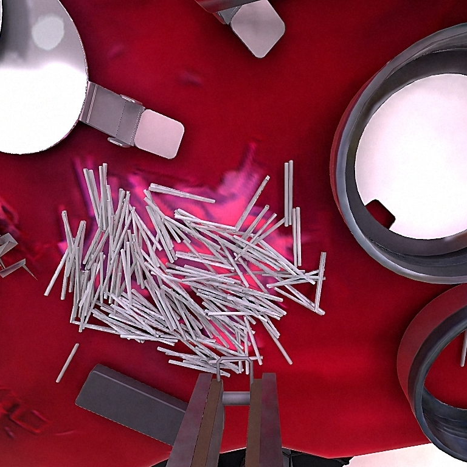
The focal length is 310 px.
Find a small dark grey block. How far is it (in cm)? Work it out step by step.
Position in the image: (150, 414)
Endpoints: (123, 425), (141, 382)
Span in the image = sqrt((141 - 123)**2 + (425 - 382)**2) = 47 px
Physical span ~ 2.1 cm
Depth = focal length * physical span / span in the image = 310 * 2.1 / 47 = 13.9 cm
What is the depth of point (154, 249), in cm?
12.0
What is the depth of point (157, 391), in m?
0.138
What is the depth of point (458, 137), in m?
0.104
